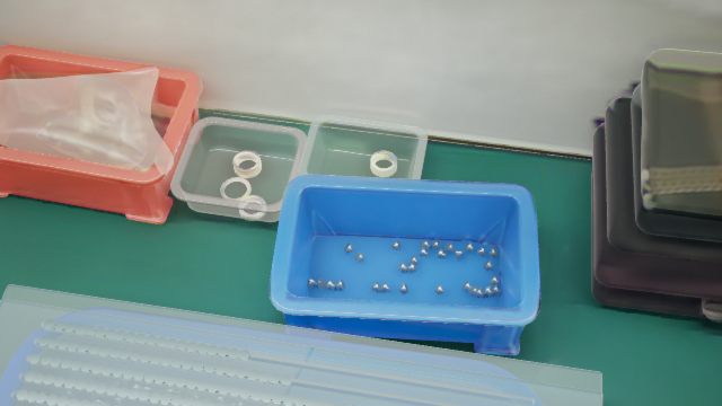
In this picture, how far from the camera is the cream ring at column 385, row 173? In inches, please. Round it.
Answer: 24
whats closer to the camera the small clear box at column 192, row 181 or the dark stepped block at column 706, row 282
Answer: dark stepped block
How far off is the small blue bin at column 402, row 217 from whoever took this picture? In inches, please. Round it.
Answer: 23
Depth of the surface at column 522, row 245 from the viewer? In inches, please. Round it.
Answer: 21
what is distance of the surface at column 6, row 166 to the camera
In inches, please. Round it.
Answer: 23
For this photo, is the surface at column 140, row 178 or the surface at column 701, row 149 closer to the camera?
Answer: surface at column 701, row 149
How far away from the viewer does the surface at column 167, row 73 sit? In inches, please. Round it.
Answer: 24
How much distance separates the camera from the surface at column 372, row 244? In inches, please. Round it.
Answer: 23
